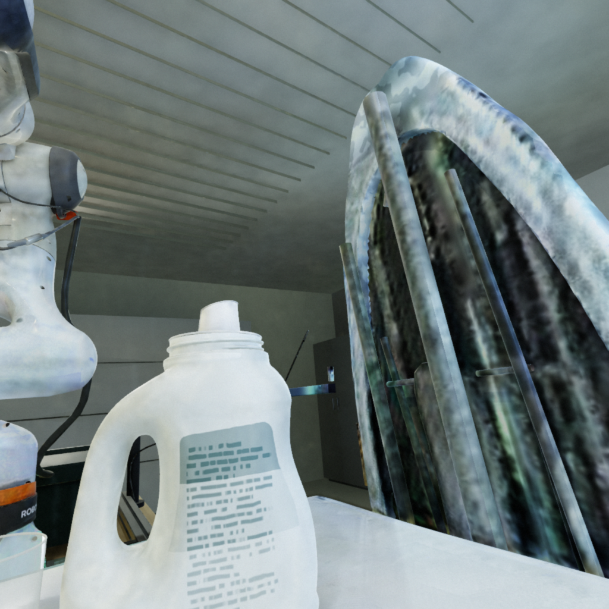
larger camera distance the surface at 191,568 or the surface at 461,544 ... surface at 461,544
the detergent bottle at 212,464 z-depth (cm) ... 22.5
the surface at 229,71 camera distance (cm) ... 181.2
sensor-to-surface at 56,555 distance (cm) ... 79.0
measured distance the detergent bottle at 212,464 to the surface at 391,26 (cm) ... 198.5
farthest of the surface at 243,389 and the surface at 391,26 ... surface at 391,26
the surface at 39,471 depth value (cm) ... 61.9
